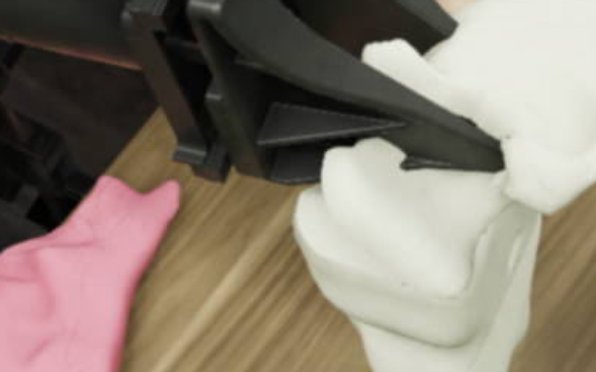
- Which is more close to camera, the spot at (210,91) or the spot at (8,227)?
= spot at (210,91)
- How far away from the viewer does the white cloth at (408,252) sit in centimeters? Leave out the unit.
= 51.2
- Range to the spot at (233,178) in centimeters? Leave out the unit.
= 103.3
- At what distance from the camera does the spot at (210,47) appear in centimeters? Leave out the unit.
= 46.1
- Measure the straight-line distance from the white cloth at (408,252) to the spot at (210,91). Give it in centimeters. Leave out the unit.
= 7.9
